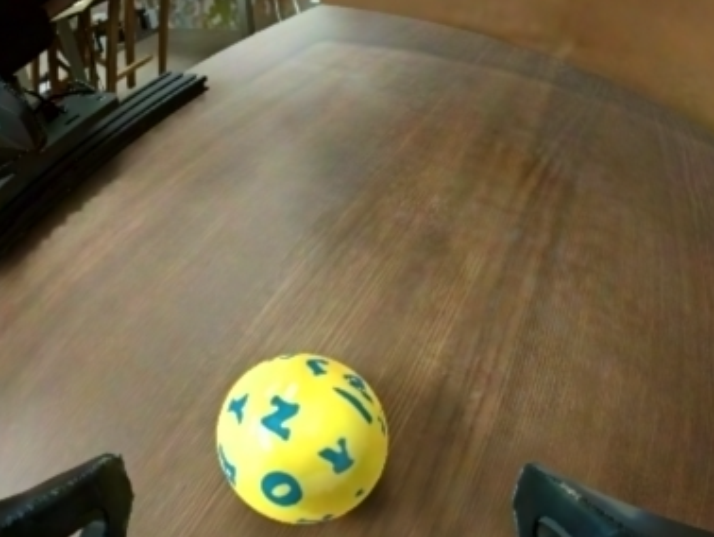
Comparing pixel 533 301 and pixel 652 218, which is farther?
pixel 652 218

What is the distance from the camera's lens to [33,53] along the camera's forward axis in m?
0.132

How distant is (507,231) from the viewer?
27.7 centimetres

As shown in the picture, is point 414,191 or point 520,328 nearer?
point 520,328

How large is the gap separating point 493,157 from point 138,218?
0.908 ft

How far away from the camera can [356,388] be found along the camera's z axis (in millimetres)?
144

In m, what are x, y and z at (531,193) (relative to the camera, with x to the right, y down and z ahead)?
(0.133, -0.058, 0.307)

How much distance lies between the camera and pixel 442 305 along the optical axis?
9.26 inches

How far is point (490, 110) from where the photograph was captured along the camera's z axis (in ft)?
1.279

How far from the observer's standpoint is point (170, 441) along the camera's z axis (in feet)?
0.579

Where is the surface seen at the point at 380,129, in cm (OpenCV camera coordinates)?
(2.1, -11.8, 35.2)

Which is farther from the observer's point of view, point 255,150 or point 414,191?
point 255,150

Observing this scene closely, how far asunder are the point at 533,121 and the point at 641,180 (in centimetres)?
11.8

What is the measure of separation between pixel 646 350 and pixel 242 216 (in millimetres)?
273

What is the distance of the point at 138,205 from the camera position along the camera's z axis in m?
0.284

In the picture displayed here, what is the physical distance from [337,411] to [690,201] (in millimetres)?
402

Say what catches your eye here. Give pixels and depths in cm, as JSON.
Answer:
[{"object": "yellow ball", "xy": [318, 426], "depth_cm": 12.6}]

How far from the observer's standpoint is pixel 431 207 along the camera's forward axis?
28.9cm
